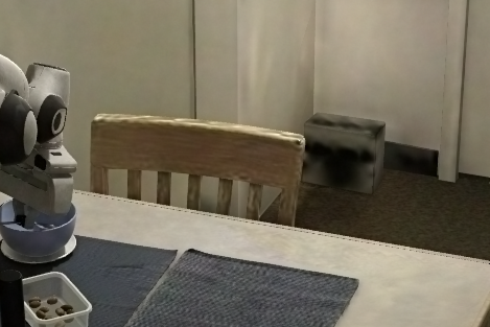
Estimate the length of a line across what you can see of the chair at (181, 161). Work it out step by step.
True size ≈ 42.1 cm
Opposite edges: (90, 146), (299, 181)
Apparent size = sqrt((299 - 90)^2 + (181 - 146)^2) = 212 px
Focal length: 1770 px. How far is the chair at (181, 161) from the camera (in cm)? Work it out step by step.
Distance = focal length * true size / apparent size = 1770 * 42.1 / 212 = 351.5 cm
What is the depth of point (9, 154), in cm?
262.7
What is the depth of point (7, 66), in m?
2.729
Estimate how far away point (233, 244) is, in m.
3.254
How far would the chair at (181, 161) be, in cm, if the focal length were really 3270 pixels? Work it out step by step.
Distance = focal length * true size / apparent size = 3270 * 42.1 / 212 = 649.4 cm
